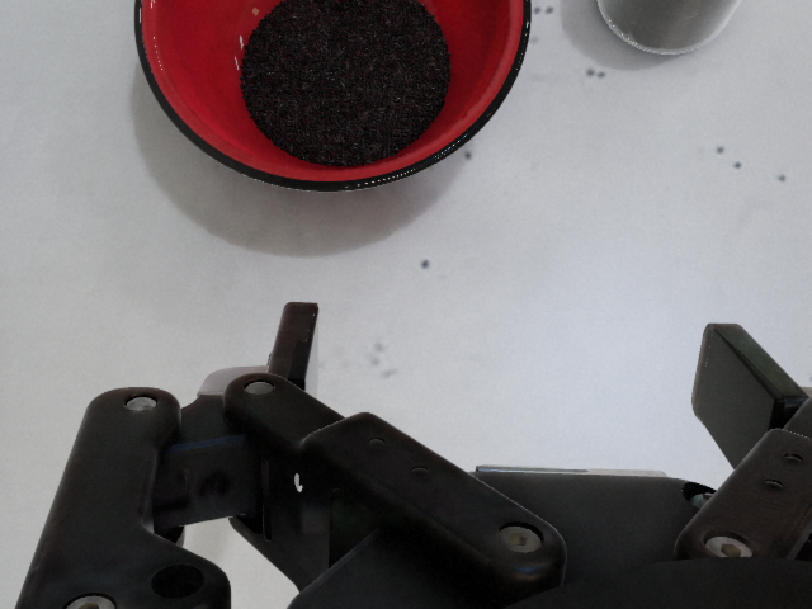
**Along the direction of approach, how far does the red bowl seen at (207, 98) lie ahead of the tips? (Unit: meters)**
about 0.20 meters

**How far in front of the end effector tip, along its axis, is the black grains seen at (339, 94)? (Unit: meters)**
about 0.21 meters

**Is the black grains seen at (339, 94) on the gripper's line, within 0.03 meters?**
no

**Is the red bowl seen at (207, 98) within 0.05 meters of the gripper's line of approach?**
no

